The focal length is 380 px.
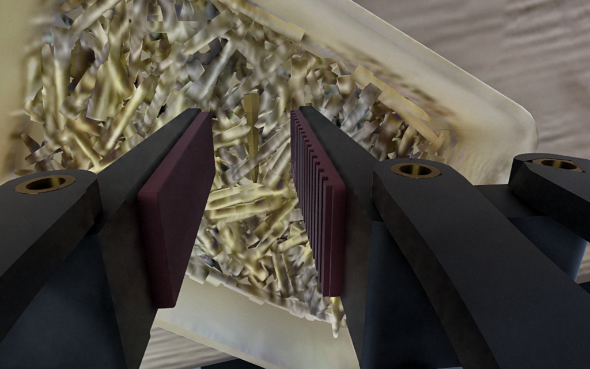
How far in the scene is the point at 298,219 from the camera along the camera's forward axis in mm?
147

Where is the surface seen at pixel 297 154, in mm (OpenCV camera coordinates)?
(1, -8, 104)

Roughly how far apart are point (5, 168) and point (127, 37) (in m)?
0.07

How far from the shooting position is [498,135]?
0.435 ft

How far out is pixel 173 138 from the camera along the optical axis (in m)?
0.08

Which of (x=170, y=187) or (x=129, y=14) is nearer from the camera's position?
(x=170, y=187)

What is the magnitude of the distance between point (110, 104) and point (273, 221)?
70 millimetres

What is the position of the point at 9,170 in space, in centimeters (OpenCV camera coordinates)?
(-10.5, -0.5, 13.8)

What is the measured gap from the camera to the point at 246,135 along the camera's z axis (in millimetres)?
137

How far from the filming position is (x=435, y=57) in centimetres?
11.3

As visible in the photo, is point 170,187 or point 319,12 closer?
point 170,187

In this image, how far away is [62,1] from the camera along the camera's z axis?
125 millimetres

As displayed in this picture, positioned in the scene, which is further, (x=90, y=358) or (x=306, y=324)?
(x=306, y=324)

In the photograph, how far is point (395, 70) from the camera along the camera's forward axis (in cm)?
12.7

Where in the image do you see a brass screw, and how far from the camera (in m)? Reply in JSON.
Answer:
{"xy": [253, 97], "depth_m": 0.130}

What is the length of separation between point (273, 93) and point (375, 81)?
3.7 centimetres

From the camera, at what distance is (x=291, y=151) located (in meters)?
0.12

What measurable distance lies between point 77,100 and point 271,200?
7.5 centimetres
